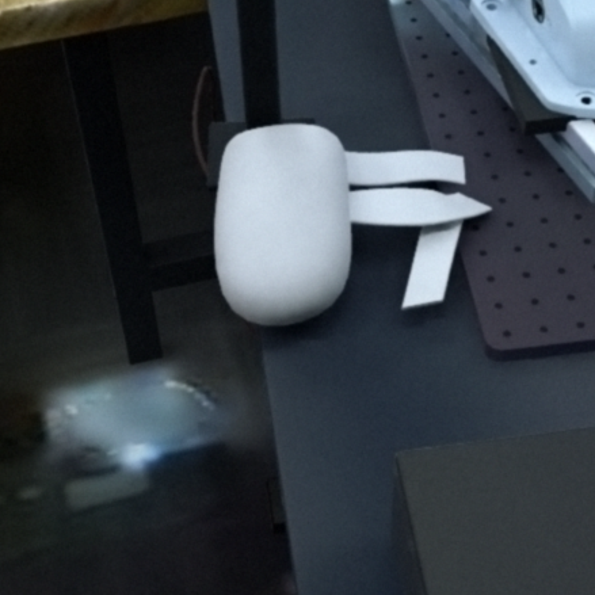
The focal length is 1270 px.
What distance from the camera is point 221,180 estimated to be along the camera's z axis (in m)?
0.899

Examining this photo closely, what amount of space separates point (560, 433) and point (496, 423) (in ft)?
0.391

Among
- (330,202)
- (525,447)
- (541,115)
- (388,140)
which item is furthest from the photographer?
(388,140)

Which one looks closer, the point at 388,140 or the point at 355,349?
the point at 355,349

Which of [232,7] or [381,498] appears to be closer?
[381,498]

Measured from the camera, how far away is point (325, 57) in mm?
1079

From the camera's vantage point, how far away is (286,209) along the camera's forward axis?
0.853 metres

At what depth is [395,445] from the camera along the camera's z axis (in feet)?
2.676

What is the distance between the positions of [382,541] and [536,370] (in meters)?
0.168

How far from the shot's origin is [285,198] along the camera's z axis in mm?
858

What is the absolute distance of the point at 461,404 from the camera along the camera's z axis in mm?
835

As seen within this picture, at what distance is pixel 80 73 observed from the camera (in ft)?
4.854

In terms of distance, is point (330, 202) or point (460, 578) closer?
point (460, 578)

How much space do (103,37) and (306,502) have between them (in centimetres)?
81.8

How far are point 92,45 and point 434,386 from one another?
0.773m

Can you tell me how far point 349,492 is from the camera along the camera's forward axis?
793 mm

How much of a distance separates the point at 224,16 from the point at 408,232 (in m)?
0.305

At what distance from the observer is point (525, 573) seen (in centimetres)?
64.8

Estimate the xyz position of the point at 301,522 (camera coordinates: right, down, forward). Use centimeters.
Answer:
(0.2, 13.8, 78.1)

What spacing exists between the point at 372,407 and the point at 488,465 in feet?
0.508

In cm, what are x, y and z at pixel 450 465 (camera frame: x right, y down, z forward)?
(8.4, 9.2, 69.4)

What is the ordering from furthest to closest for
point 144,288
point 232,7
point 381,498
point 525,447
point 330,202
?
point 144,288 → point 232,7 → point 330,202 → point 381,498 → point 525,447

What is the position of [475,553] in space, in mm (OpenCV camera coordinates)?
(92, 133, 657)
